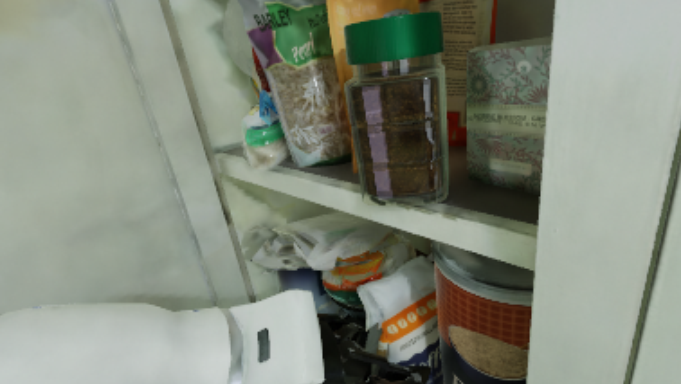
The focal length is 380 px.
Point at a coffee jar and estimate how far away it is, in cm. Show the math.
Location: (417, 114)
Endpoints: (391, 61), (412, 205)
Span in pixels = sqrt((412 - 391)**2 + (205 - 61)**2) = 146 px
Real span ~ 9.2 cm
Distance from the camera = focal length * real span / span in pixels = 380 * 9.2 / 146 = 23.9 cm
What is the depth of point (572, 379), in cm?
19.7
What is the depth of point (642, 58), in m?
0.129
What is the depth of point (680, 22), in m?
0.119
